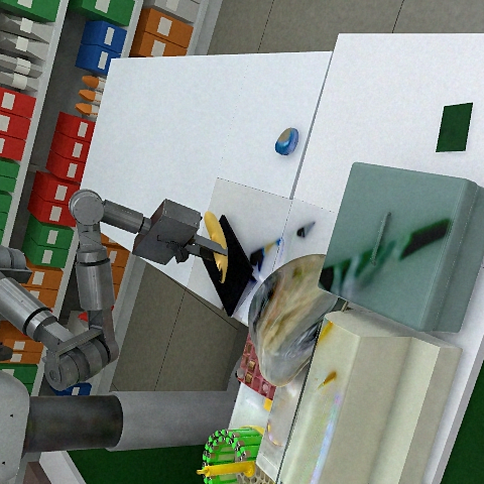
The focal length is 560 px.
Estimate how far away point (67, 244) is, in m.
3.022
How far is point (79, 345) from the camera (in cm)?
110.9
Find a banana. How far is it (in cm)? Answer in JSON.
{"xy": [210, 226], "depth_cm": 126.5}
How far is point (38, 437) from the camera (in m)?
1.373
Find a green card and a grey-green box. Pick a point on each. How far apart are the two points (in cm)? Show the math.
Green card: pixel (454, 140), depth ≈ 90.4 cm
Grey-green box: pixel (432, 232), depth ≈ 79.2 cm
Offset in the image plane ≈ 17.1 cm
Depth offset = 90.4 - 79.2 = 11.2 cm
Straight-line distance = √(offset in the image plane² + depth offset²) = √(17.1² + 11.2²) = 20.4 cm
